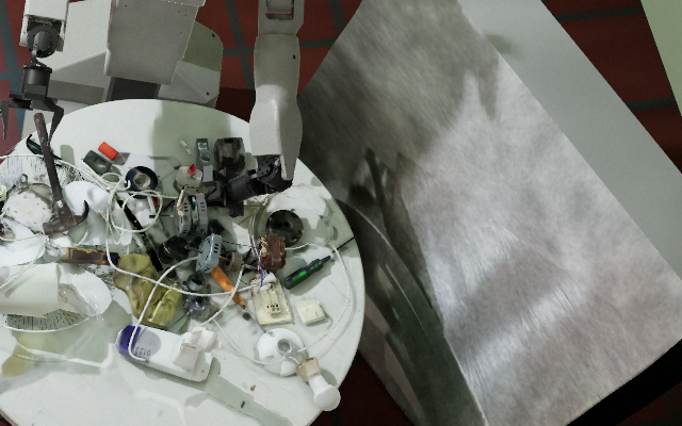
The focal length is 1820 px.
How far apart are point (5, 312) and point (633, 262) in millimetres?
1362

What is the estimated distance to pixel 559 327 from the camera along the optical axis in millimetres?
4139

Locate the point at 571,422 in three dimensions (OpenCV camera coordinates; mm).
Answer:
(541, 491, 4278)

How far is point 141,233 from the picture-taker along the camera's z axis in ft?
13.833

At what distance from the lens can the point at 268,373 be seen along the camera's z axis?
13.619 ft

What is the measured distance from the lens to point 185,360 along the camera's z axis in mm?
4036

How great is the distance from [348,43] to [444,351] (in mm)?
834

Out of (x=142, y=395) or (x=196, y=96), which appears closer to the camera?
(x=142, y=395)

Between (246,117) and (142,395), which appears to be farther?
(246,117)

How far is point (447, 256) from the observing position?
4377 mm

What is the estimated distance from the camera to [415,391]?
4.823 meters

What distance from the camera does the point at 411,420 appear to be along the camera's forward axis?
16.193 feet

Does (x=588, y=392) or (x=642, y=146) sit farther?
(x=588, y=392)

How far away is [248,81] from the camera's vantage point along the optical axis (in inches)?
208.13

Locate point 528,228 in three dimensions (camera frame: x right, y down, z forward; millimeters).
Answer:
(417, 34, 4068)

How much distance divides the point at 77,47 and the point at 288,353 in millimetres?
1107

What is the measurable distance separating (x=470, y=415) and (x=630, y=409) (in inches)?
19.12
